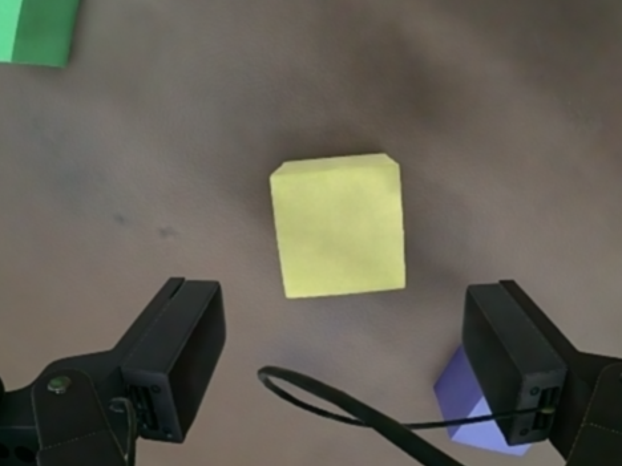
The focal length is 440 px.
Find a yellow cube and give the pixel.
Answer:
(332, 223)

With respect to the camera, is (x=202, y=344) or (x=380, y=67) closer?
(x=202, y=344)

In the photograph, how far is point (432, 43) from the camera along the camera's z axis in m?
0.229

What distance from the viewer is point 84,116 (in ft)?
0.833

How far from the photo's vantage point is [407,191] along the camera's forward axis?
10.02 inches

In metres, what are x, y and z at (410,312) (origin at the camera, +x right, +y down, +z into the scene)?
(0.064, 0.052, 0.276)

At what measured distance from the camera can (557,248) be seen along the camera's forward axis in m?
0.258

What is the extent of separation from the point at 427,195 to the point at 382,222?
0.067 meters

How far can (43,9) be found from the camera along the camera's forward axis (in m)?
0.199

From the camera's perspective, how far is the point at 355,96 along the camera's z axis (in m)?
0.241

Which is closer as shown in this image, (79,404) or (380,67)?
(79,404)

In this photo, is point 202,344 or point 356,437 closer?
point 202,344

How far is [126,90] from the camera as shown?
248 millimetres

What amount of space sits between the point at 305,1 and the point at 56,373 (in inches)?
9.00

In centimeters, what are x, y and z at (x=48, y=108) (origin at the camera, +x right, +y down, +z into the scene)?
(-18.1, -8.4, 25.4)

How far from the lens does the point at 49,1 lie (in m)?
0.202

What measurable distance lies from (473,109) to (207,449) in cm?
32.1

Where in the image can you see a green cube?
(15, 28)

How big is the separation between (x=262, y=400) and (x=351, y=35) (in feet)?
0.831
